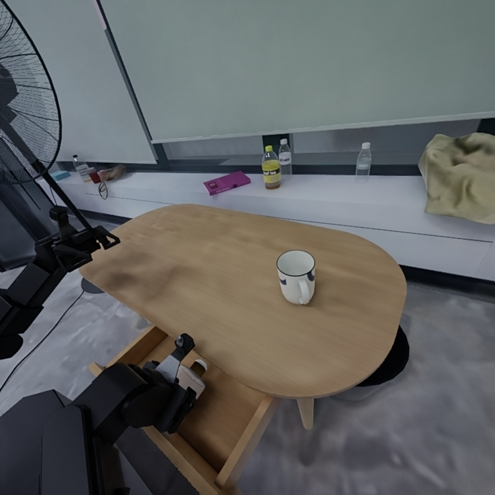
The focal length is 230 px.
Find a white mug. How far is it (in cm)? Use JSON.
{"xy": [300, 270], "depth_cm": 53.3}
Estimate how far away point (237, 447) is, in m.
0.360
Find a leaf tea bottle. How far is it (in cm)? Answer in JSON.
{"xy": [271, 180], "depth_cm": 113.3}
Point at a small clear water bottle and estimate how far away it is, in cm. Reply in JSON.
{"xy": [365, 168], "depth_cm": 100.2}
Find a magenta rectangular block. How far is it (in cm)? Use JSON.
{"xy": [229, 182], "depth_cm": 128.6}
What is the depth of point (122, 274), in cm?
71.0
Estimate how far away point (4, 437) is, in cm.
58.5
